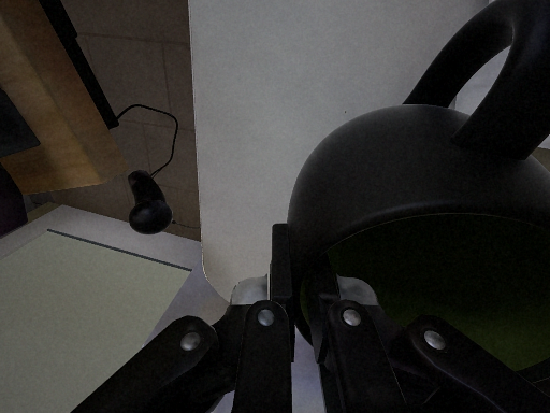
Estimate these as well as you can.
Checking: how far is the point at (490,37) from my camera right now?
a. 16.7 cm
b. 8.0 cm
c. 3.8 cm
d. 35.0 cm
b
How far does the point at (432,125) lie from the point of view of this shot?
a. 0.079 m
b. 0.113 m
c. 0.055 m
a
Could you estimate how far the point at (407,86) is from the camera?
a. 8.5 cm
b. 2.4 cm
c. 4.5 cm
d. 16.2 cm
d
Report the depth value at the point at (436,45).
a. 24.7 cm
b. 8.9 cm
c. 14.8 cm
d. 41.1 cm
c
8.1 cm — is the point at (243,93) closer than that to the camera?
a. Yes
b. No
b
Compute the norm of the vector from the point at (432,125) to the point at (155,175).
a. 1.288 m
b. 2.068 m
a
